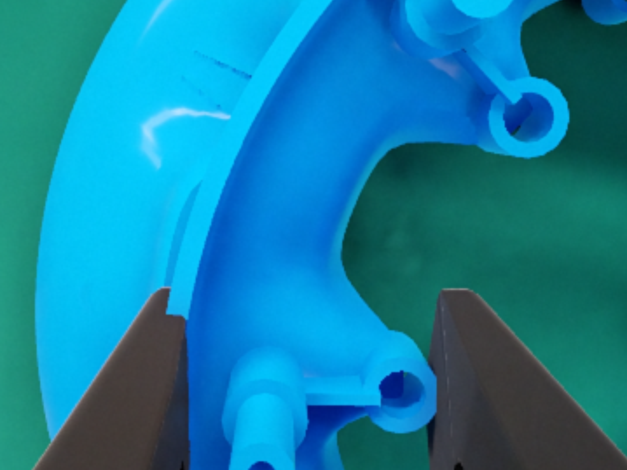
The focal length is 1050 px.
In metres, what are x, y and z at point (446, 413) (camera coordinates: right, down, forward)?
(0.011, 0.015, 0.089)

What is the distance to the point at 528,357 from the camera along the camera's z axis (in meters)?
0.079

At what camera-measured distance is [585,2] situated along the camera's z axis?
0.486 feet

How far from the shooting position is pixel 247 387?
8.4cm

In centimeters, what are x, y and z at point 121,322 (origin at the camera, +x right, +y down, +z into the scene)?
(-2.2, 1.0, 12.1)

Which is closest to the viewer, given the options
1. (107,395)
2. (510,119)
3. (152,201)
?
(107,395)

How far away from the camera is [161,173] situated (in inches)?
4.67

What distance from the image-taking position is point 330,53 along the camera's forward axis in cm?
9.2

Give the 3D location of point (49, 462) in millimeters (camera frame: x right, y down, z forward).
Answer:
(-16, 14, 64)

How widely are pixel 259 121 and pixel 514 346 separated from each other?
0.027 m

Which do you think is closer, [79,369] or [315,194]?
[315,194]

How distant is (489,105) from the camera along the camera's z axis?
3.61 inches

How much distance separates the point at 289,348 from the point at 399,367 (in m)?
0.010

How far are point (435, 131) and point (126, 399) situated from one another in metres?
0.045

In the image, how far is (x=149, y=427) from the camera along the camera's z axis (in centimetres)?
6.8

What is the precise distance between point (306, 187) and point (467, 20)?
3.0 centimetres

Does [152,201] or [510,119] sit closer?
[510,119]

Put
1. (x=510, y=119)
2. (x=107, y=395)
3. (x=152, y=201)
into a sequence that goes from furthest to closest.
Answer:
(x=152, y=201) > (x=510, y=119) > (x=107, y=395)

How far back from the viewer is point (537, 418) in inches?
2.76

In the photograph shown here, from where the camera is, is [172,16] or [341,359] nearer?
[341,359]

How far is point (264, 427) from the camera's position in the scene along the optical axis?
7.5 centimetres

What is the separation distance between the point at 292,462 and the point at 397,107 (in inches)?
1.52

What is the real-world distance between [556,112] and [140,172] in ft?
0.163
